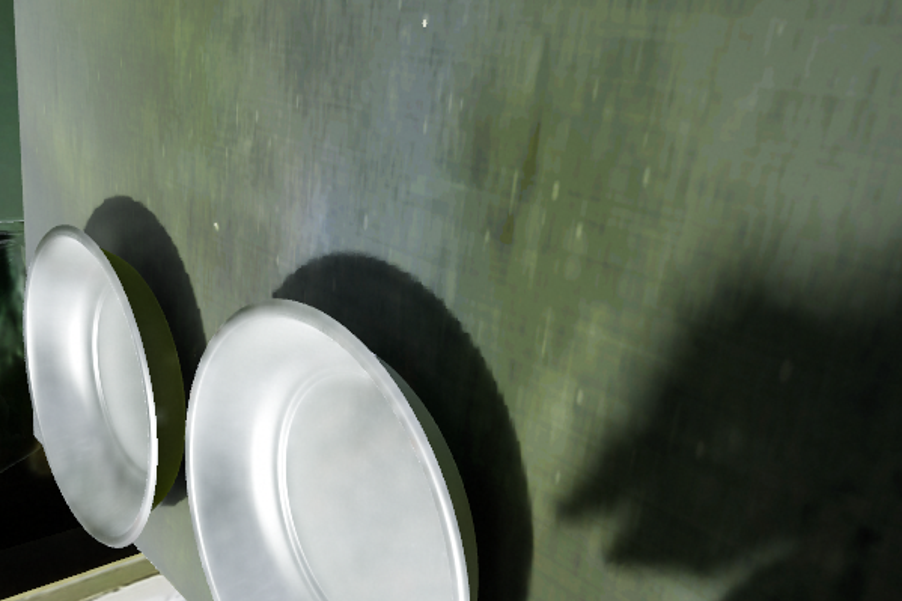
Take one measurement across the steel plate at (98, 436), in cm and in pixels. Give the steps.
True span ≈ 15.3 cm
Edge pixels: (74, 225), (137, 539)
Apparent span = sqrt((137 - 74)^2 + (539 - 225)^2) = 320 px
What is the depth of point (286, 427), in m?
0.323
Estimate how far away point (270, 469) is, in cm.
33.2
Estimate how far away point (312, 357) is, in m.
0.298
